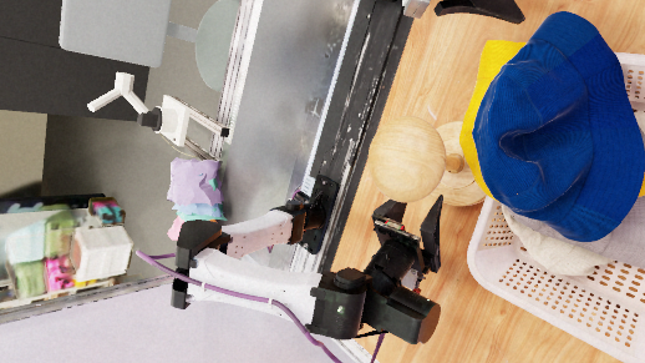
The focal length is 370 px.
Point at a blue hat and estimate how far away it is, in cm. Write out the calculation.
Position in the image: (588, 157)
Endpoints: (495, 76), (642, 183)
Apparent span = sqrt((642 - 495)^2 + (183 - 76)^2) = 182 px
Physical span: about 21.0 cm
Depth = focal length * physical span / apparent span = 370 * 21.0 / 182 = 42.7 cm
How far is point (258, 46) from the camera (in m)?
1.090
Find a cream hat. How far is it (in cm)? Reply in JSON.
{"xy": [553, 258], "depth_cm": 54.1}
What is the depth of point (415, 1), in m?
0.469
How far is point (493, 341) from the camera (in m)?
0.648
